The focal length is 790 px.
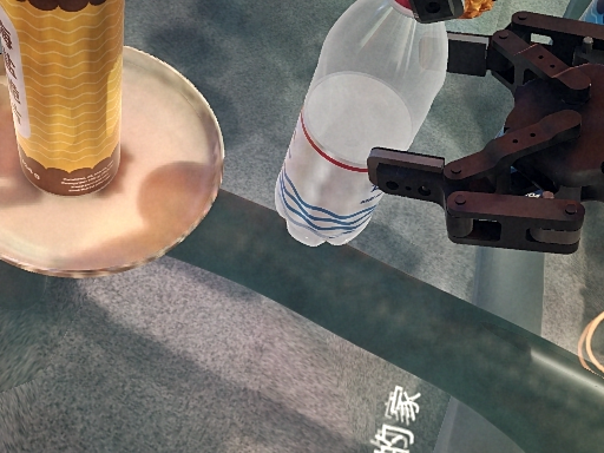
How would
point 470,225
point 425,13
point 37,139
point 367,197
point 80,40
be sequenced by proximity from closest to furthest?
1. point 425,13
2. point 470,225
3. point 80,40
4. point 367,197
5. point 37,139

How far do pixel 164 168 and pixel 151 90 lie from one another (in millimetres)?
70

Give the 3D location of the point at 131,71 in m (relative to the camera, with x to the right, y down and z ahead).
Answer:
(-0.130, -0.118, 0.604)

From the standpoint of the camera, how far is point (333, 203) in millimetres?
455

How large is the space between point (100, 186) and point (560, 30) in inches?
12.42

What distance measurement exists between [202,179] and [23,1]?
0.206 m

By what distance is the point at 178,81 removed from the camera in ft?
1.956

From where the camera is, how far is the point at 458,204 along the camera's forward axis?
0.356m

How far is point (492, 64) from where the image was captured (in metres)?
0.434

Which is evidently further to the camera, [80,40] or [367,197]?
[367,197]

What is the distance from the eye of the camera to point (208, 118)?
585 millimetres

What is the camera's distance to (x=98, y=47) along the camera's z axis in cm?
42.9

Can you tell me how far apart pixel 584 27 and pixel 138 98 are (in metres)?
0.327

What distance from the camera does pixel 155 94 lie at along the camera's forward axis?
60.1 centimetres

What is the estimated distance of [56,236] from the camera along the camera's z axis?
528 millimetres

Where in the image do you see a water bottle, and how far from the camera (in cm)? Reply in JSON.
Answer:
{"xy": [369, 46], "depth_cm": 36.5}

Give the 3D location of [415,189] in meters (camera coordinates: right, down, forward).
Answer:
(0.055, -0.018, 0.381)

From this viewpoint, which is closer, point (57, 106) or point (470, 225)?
point (470, 225)
